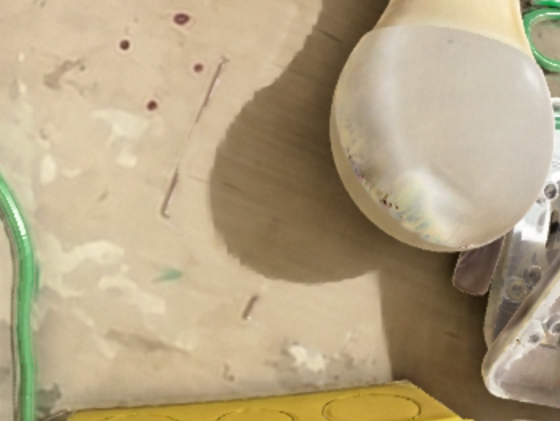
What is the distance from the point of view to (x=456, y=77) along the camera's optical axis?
0.121 meters

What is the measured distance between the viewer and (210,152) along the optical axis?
0.165 m

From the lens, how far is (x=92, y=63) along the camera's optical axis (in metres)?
0.159

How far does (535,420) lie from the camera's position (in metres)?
0.186

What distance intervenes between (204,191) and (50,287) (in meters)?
0.050

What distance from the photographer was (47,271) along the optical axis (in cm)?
16.1

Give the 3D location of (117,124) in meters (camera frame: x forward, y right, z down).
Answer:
(0.161, -0.043, -0.023)

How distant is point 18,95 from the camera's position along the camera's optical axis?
0.513ft

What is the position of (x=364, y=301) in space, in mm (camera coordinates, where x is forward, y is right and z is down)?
(174, 24, 25)

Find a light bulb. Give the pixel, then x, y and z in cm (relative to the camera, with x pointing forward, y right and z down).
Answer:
(468, 85), at (12.1, 3.8, -2.5)

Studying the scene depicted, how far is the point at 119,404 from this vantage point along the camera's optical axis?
0.167m

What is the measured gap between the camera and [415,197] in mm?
127

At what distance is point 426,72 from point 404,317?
79 mm

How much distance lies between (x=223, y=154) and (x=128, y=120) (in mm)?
27
